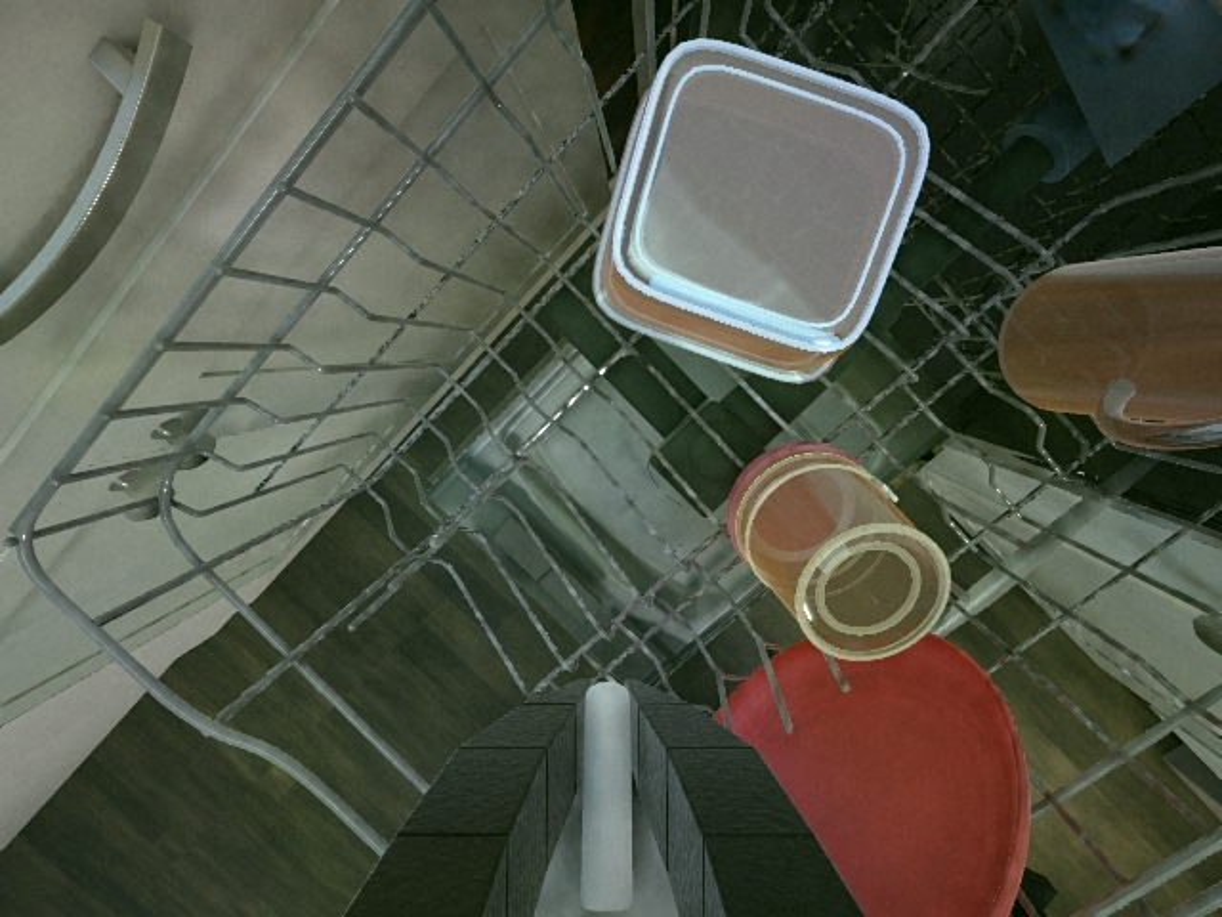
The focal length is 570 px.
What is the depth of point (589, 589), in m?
0.690
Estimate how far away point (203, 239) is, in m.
0.270
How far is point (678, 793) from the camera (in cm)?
9.6
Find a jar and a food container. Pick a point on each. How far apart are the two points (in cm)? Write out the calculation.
Jar: pixel (841, 562), depth ≈ 22.7 cm
Food container: pixel (739, 209), depth ≈ 20.9 cm
Offset across the image ≈ 14.1 cm
Depth offset = 22.7 - 20.9 = 1.8 cm
Straight-line distance = √(offset across the image² + depth offset²) = √(14.1² + 1.8²) = 14.2 cm
